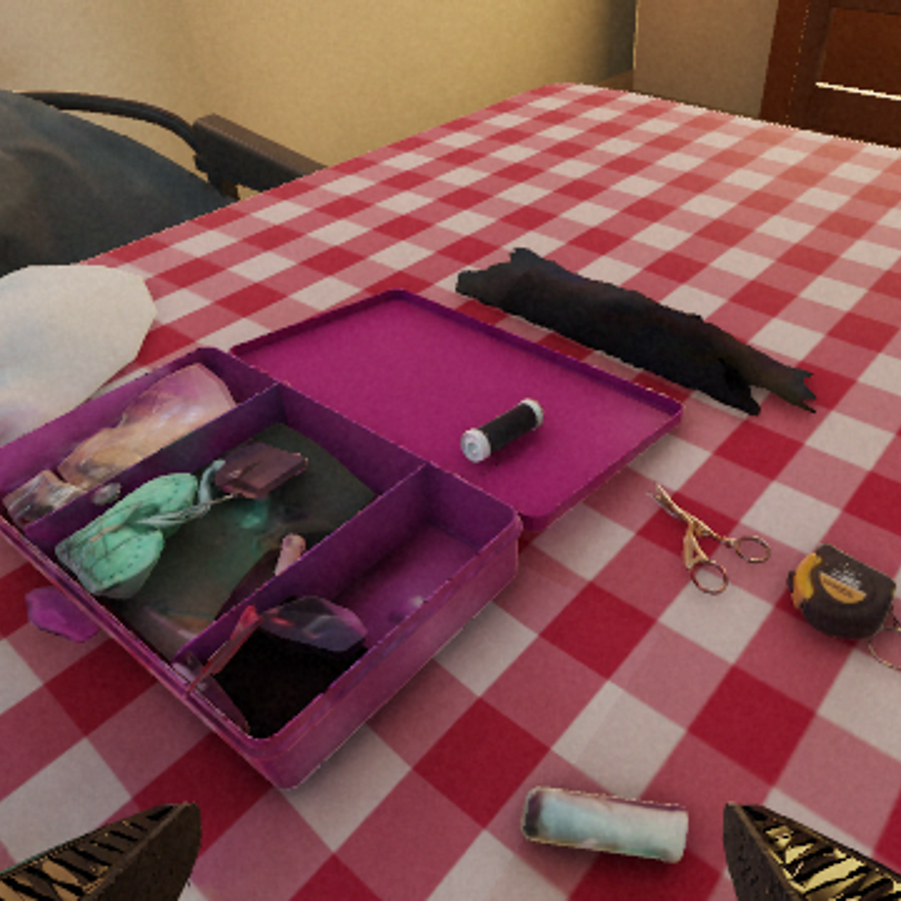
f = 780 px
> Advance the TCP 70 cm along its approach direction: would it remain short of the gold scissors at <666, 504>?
Nope.
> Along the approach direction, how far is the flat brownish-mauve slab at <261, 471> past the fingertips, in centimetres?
Approx. 29.3 cm.
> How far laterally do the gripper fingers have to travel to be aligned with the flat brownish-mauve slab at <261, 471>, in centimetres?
14.0 cm left, more or less.
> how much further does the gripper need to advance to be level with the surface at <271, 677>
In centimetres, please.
18.3 cm along the approach axis.
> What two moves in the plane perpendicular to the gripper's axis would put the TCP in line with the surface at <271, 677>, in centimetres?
Shift 10.4 cm left and 8.2 cm down.
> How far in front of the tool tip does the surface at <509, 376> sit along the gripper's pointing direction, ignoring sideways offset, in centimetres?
The surface at <509, 376> is 43.2 cm ahead.
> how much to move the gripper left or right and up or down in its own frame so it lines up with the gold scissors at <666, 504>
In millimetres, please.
Move 97 mm right and 39 mm down.
